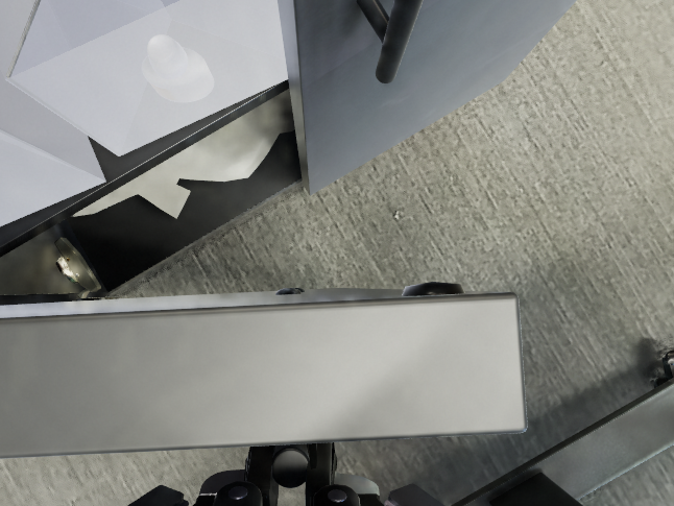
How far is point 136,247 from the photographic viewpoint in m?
0.78

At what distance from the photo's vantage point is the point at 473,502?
803 mm

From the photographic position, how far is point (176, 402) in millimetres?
80

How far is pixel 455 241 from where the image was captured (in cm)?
91.4

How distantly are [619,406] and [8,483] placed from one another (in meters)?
0.92

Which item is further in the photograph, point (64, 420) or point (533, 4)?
point (533, 4)

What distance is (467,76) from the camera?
2.144 feet

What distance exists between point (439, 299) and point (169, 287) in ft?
2.81

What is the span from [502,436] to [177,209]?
57.7 centimetres

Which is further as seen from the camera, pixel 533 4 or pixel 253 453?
pixel 533 4

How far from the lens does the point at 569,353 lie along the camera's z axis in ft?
3.00

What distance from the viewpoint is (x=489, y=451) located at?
0.90 meters

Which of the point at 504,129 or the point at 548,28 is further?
the point at 504,129

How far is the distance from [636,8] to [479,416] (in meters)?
1.04

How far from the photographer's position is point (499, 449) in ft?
2.96

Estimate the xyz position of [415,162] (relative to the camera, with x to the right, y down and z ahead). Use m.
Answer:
(0.119, -0.138, 0.917)

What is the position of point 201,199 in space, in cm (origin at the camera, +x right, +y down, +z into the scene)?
(-17.9, -7.0, 78.9)

